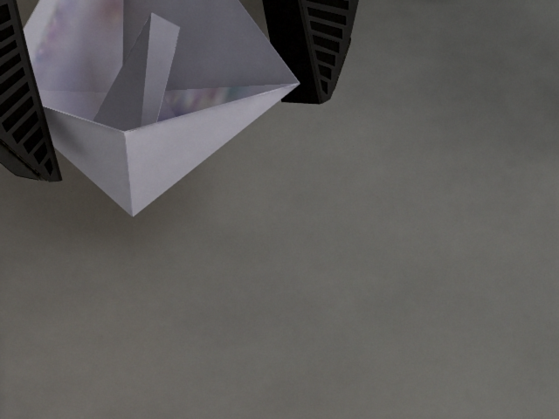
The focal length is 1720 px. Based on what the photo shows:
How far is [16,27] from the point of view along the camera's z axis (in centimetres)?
51.5

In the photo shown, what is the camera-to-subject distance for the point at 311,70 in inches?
22.16

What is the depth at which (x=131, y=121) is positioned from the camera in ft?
1.821

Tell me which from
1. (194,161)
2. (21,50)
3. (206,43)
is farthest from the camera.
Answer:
(206,43)

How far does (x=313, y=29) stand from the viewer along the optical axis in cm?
56.3

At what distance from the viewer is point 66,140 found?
537 millimetres

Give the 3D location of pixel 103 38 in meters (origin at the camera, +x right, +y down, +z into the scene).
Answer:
(-0.062, -0.060, 0.609)

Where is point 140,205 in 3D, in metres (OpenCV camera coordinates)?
(-0.044, -0.001, 0.549)

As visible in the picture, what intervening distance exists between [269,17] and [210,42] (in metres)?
0.026

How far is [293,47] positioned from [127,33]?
0.076 metres

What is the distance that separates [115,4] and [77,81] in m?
0.033

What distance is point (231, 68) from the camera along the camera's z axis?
0.588 meters

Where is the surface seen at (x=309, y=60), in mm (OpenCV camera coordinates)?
(10, -49, 562)

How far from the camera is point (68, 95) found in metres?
0.597

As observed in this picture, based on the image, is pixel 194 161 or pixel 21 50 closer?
pixel 21 50

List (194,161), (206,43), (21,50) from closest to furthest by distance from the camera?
(21,50) → (194,161) → (206,43)

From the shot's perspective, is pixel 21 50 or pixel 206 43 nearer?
pixel 21 50

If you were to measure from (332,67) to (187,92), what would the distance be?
0.203 feet

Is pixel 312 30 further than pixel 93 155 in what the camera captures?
Yes

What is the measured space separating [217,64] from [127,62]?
4.5cm

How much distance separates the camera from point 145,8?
60.9 cm

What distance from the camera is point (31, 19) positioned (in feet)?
1.892
